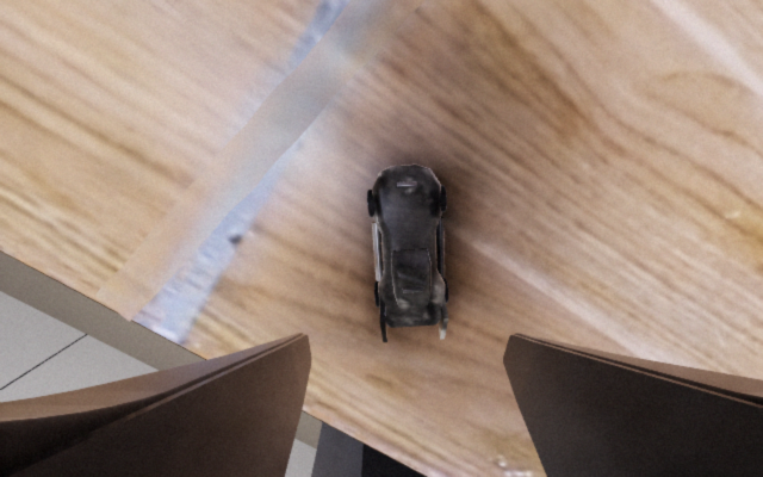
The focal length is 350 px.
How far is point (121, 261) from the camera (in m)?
0.147
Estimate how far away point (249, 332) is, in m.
0.155
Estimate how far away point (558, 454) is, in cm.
7.3
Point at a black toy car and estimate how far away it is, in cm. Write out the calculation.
Pixel: (415, 289)
Opposite edges: (406, 164), (408, 326)
Apparent size = √((408 - 406)² + (326 - 164)²) = 162 px
Real size ≈ 6.3 cm
Distance from the camera = focal length × real size / apparent size = 350 × 6.3 / 162 = 13.6 cm
